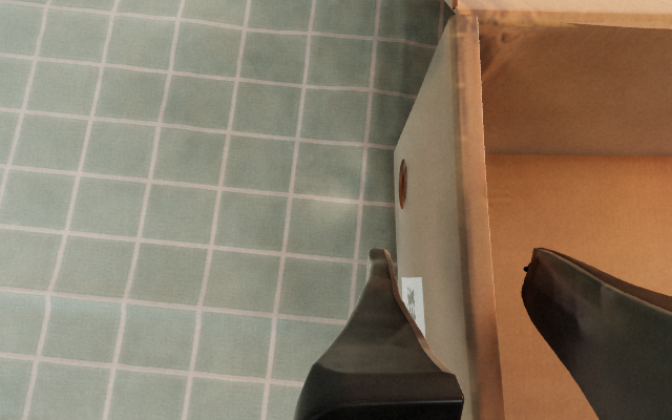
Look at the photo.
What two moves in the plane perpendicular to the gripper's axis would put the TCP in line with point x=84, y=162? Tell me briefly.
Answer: 0.206m left and 0.005m up to line up with point x=84, y=162.
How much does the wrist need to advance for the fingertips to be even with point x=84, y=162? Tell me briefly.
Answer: Roughly 0.130m.
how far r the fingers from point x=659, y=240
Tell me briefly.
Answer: 0.200m in a straight line.
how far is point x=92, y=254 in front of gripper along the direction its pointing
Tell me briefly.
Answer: Estimated 0.097m.
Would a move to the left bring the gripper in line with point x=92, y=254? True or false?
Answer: True.
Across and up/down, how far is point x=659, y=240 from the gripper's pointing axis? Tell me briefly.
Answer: Shift 0.171m right and 0.040m down.
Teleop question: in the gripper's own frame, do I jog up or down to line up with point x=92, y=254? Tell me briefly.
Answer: Move the gripper down.
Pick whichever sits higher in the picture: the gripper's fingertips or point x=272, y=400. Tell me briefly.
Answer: In the picture, the gripper's fingertips appear higher than point x=272, y=400.
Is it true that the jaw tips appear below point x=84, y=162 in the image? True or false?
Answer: True.
